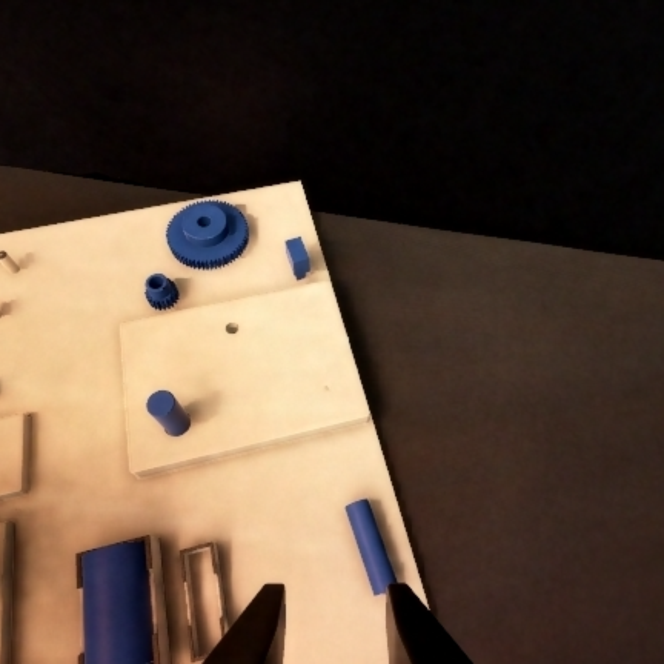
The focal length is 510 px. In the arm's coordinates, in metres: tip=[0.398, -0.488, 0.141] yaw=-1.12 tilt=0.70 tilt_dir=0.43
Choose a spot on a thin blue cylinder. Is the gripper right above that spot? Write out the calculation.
Thin blue cylinder: at (354, 512)
Spot straight below the gripper: (328, 600)
Gap right in the picture: about 0.015 m
Gap up in the picture: about 0.045 m
Picture right, in the arm's axes = (cos(yaw), sin(yaw)) = (cos(-1.12), sin(-1.12)) = (0.436, -0.900)
Picture up, in the arm's axes = (-sin(yaw), cos(yaw)) = (0.900, 0.436)
Move = gap right * picture right + gap up * picture up = 0.015 * (0.436, -0.900) + 0.045 * (0.900, 0.436) = (0.047, 0.006) m
Goal = tip + move = (0.398, -0.488) + (0.047, 0.006) = (0.445, -0.482) m
Length of the move = sqrt(0.047^2 + 0.006^2) = 0.047 m
Lined up (within 0.02 m)? 0.047 >= 0.02, so no
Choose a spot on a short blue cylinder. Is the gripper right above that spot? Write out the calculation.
Short blue cylinder: at (177, 421)
Spot straight below the gripper: (328, 600)
Gap right in the picture: about -0.089 m
Gap up in the picture: about 0.093 m
Picture right, in the arm's axes = (cos(yaw), sin(yaw)) = (cos(-1.12), sin(-1.12)) = (0.436, -0.900)
Picture up, in the arm's axes = (-sin(yaw), cos(yaw)) = (0.900, 0.436)
Move = gap right * picture right + gap up * picture up = -0.089 * (0.436, -0.900) + 0.093 * (0.900, 0.436) = (0.045, 0.121) m
Goal = tip + move = (0.398, -0.488) + (0.045, 0.121) = (0.443, -0.367) m
Length of the move = sqrt(0.045^2 + 0.121^2) = 0.129 m
Lined up (within 0.02 m)? 0.129 >= 0.02, so no
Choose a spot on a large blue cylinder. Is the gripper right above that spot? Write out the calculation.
Large blue cylinder: at (125, 575)
Spot straight below the gripper: (328, 600)
Gap right in the picture: about -0.105 m
Gap up in the picture: about 0.012 m
Picture right, in the arm's axes = (cos(yaw), sin(yaw)) = (cos(-1.12), sin(-1.12)) = (0.436, -0.900)
Picture up, in the arm's axes = (-sin(yaw), cos(yaw)) = (0.900, 0.436)
Move = gap right * picture right + gap up * picture up = -0.105 * (0.436, -0.900) + 0.012 * (0.900, 0.436) = (-0.035, 0.100) m
Goal = tip + move = (0.398, -0.488) + (-0.035, 0.100) = (0.363, -0.388) m
Length of the move = sqrt((-0.035)^2 + 0.100^2) = 0.106 m
Lined up (within 0.02 m)? 0.106 >= 0.02, so no
